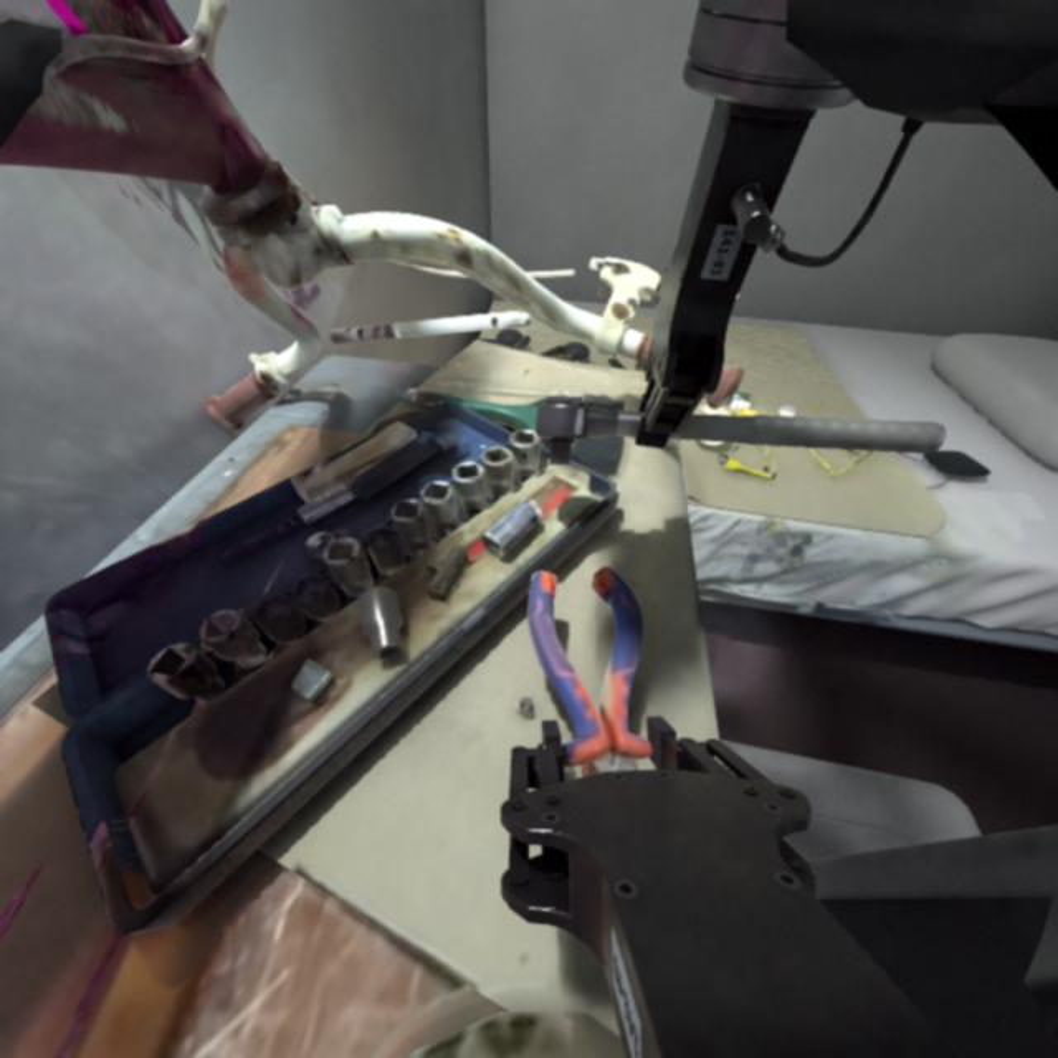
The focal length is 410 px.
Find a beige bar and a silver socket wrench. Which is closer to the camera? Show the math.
Beige bar: at (309, 491), depth ~ 31.3 cm
Silver socket wrench: at (863, 433), depth ~ 22.8 cm
Comparison: 22.8 < 31.3
Closer to the camera: silver socket wrench
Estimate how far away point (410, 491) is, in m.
0.34
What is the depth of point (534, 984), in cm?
16.4
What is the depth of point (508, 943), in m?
0.17
